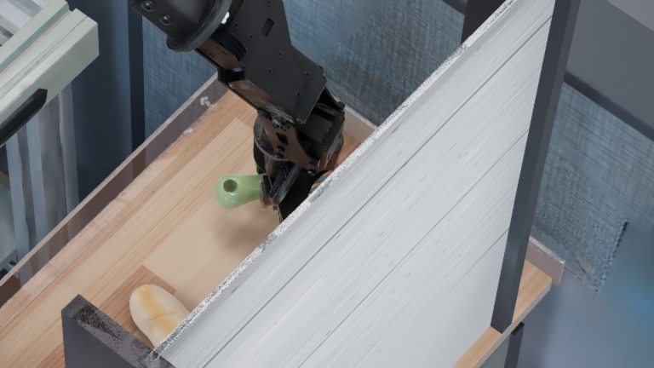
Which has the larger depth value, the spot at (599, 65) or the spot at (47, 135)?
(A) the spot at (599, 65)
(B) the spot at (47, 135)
(B)
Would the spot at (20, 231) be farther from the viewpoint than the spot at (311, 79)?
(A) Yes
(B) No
(A)
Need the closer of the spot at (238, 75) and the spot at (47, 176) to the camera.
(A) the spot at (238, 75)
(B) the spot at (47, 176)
(A)
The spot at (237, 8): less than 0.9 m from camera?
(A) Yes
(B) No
(B)
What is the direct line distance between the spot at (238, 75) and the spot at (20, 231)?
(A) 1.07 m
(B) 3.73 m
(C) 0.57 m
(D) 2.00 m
(C)
